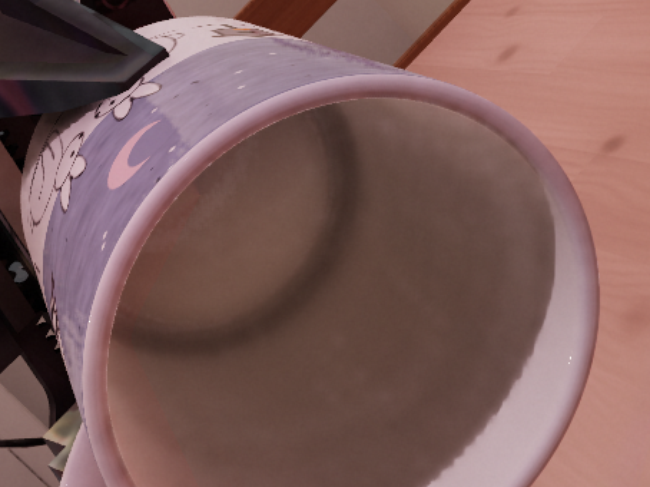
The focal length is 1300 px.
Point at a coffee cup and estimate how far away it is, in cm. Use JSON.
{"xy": [387, 335], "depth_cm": 24.1}
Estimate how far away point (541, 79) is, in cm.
66.8
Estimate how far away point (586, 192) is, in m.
0.543
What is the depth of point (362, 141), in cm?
25.4
